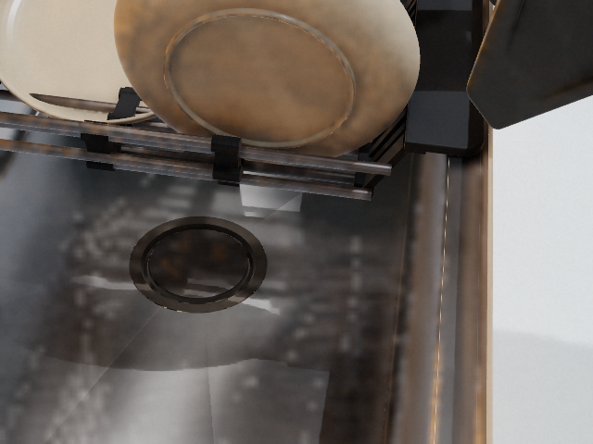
Q: Of the two, pixel (107, 190) and pixel (547, 77), which one is farther back?
A: pixel (107, 190)
Q: Of the two, pixel (13, 418) and the sink drain near (192, 266), which one is farther back?
A: the sink drain near (192, 266)
Q: Tell me how far it is between pixel (13, 418) and pixel (100, 336).
A: 9.2 centimeters
Q: Determine whether pixel (252, 338) is located at a distance greater than 100 centimeters from the camera.
A: no
Q: How far is pixel (66, 8) from me, looking through this camera?
A: 77.8 centimeters
